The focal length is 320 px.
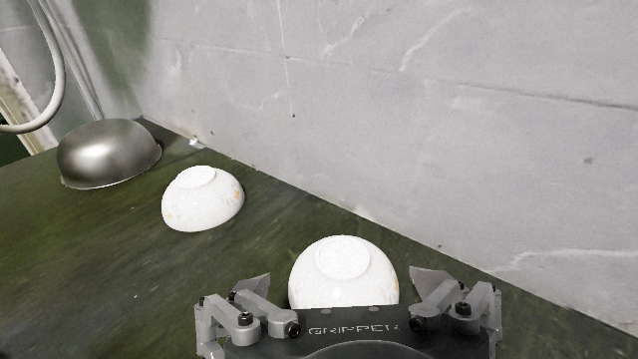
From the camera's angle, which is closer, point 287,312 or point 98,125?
point 287,312

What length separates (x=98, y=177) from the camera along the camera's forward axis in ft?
1.26

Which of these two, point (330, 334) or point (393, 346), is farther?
point (330, 334)

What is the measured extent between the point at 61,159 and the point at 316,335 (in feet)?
1.37

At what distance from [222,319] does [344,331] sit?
4.7 centimetres

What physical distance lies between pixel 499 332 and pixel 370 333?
2.84 inches

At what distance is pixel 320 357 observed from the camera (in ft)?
0.28

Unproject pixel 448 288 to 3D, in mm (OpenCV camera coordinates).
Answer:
(55, 46, 134)

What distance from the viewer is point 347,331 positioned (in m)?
0.12

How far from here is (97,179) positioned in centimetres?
38.5

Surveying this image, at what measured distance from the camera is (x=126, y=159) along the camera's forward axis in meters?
0.39

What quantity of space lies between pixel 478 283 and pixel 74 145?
44.4 centimetres

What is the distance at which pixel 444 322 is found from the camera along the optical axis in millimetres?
118

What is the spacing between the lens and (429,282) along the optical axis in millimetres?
174

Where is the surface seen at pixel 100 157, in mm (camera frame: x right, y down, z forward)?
(-262, -27, 378)

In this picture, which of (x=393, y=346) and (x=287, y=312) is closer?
(x=393, y=346)

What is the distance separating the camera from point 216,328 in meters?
0.15
